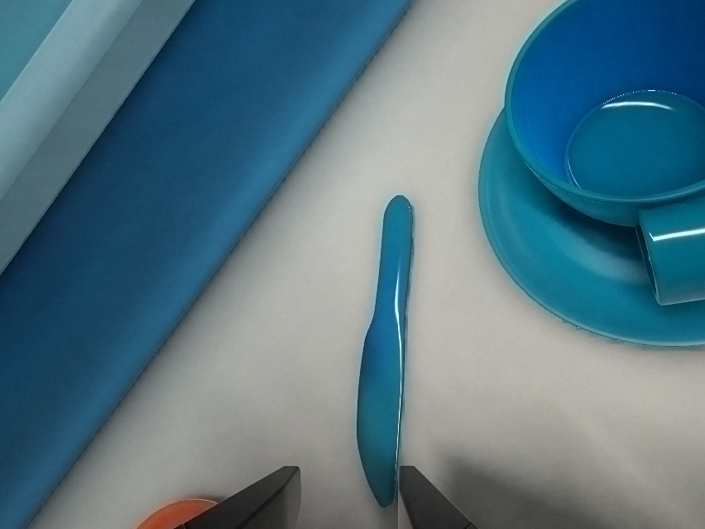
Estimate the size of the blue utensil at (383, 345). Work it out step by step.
Actual size ≈ 10.0 cm
Edge pixels: (373, 493), (395, 196)
Size in pixels = sqrt((395 - 373)^2 + (493 - 196)^2) = 298 px
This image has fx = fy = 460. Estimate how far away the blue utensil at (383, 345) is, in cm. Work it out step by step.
Distance = focal length * actual size / size in pixels = 460 * 10.0 / 298 = 15.4 cm
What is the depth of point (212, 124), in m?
0.163
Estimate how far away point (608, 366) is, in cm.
12.9
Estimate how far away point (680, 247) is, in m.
0.091
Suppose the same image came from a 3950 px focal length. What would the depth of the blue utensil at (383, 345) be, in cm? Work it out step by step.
Distance = focal length * actual size / size in pixels = 3950 * 10.0 / 298 = 132.6 cm
